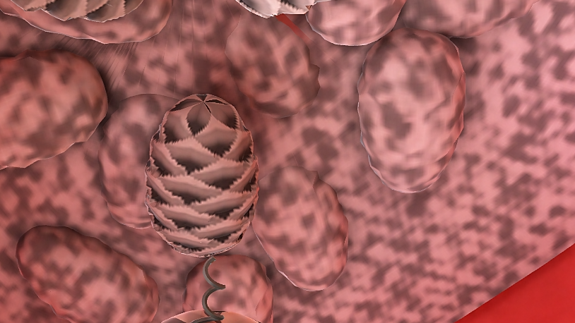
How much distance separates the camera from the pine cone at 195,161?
187 mm
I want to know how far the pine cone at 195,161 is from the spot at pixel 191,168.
2 mm
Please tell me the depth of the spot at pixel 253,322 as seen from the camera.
109 mm
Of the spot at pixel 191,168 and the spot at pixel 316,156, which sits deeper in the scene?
The spot at pixel 316,156
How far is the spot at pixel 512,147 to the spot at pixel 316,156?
47 mm
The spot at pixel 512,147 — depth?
230 mm
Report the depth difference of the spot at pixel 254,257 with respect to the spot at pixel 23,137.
48 mm
